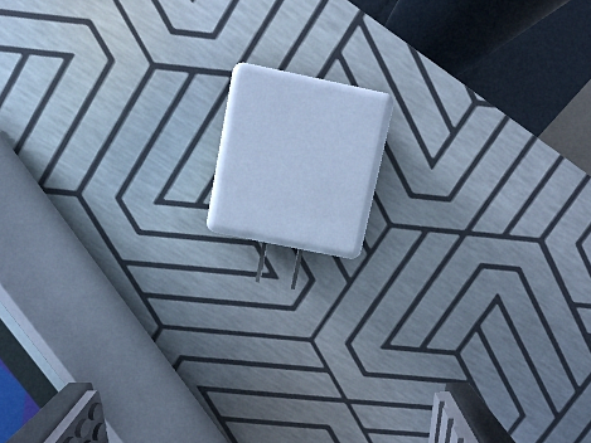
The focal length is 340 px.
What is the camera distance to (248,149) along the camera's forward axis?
0.329 feet

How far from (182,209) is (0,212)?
54 millimetres

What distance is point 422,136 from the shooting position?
12.9cm

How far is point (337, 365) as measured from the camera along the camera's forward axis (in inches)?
5.47

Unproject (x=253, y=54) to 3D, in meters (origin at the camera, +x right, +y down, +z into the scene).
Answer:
(-0.015, -0.062, 0.126)

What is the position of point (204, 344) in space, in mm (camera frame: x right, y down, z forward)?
(-37, 50, 138)

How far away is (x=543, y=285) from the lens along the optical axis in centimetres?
13.5

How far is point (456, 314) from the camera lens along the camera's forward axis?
13.7 centimetres

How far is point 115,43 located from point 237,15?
0.152 feet

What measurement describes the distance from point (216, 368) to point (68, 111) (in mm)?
115

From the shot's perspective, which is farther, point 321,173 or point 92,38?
point 92,38

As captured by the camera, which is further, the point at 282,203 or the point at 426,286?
the point at 426,286

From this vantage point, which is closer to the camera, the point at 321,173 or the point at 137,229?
the point at 321,173

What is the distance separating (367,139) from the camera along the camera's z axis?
3.93 inches

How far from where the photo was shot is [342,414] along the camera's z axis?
141mm

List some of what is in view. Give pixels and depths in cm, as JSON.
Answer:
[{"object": "white charger", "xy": [306, 145], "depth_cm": 10.0}]

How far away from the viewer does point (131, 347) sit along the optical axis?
0.124m

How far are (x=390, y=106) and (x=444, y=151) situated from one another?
0.141 feet
